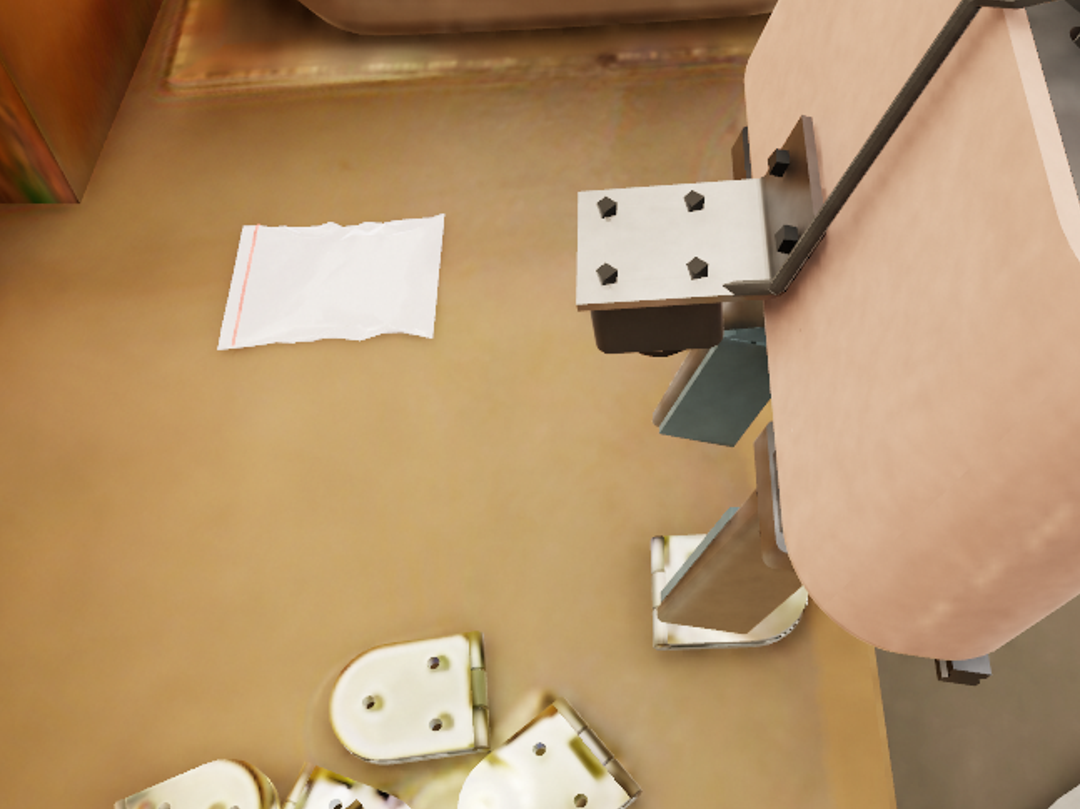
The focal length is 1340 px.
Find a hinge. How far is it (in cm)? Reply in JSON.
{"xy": [456, 699], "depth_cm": 35.8}
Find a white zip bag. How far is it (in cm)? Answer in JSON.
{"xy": [284, 282], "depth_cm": 45.2}
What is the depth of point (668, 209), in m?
0.246
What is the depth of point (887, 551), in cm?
19.5
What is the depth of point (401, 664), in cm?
36.6
